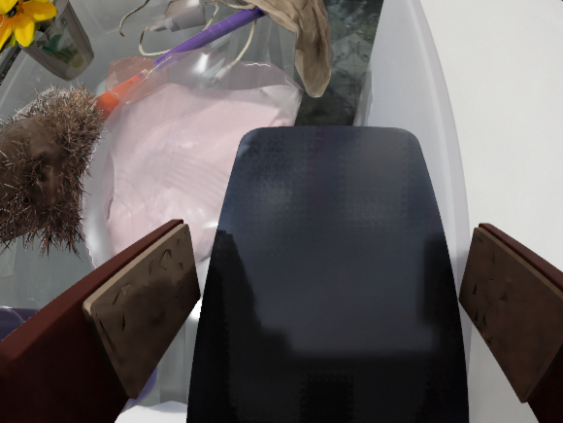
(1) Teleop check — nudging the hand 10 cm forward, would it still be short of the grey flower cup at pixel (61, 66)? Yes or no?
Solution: yes
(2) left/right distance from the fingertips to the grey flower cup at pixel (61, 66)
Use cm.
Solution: left: 32.2 cm
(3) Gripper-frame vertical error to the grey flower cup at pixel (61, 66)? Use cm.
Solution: up: 14.4 cm
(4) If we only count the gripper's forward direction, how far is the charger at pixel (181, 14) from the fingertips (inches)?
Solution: roughly 9.7 in
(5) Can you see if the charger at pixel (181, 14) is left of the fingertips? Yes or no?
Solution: yes
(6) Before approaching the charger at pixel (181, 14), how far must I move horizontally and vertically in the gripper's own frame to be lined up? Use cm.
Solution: left: 16.7 cm; up: 18.1 cm
